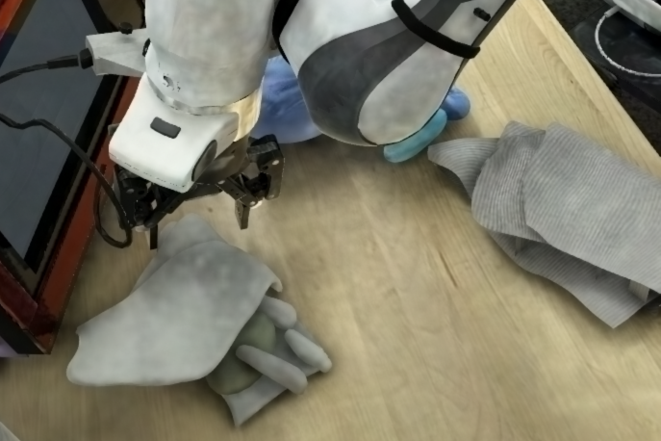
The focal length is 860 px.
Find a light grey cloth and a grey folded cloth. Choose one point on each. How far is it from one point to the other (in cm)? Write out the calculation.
Light grey cloth: at (142, 342), depth ≈ 68.7 cm
Grey folded cloth: at (535, 204), depth ≈ 72.5 cm
Gap across the image ≈ 34.2 cm
Depth gap = 72.5 − 68.7 = 3.8 cm
Distance = √(gap across the image² + depth gap²) = √(34.2² + 3.8²) = 34.4 cm
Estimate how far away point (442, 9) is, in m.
0.51
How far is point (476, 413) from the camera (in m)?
0.67
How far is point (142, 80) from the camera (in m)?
0.62
